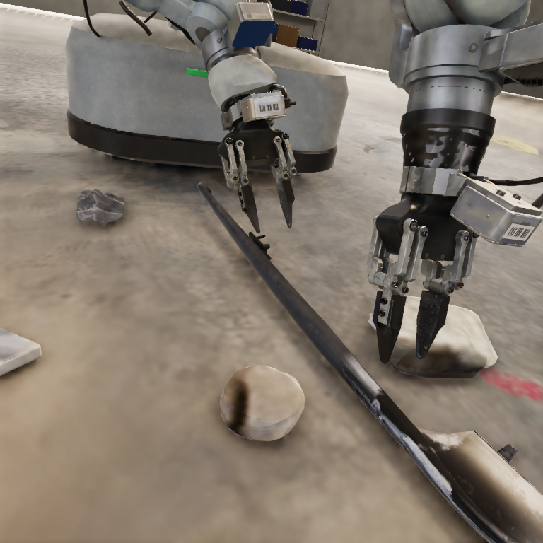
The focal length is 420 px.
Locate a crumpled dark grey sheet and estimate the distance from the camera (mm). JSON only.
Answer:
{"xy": [106, 209], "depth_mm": 686}

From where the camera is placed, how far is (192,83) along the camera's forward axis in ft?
2.423

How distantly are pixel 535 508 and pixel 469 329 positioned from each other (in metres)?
0.214

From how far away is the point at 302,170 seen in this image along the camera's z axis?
2.887 feet

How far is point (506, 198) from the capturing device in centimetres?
27.7

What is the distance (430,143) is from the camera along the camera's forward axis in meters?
0.308

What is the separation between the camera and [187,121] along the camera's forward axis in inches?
30.30

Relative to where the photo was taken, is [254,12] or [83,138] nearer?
[254,12]

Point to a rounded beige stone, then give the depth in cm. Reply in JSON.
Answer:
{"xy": [250, 390], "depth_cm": 35.9}

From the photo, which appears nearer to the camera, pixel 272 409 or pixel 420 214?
pixel 420 214

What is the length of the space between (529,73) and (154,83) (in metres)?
0.617

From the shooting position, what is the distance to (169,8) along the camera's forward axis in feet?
1.731

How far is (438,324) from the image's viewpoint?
0.359 metres

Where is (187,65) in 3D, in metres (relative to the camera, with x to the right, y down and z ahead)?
(-0.145, -0.358, 0.726)

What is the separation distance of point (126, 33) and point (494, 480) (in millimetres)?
804

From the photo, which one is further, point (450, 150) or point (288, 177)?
point (288, 177)

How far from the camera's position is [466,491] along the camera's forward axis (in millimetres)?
323

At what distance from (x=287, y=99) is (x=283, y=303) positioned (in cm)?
24.5

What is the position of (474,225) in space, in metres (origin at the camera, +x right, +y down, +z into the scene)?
(0.137, -0.031, 0.283)
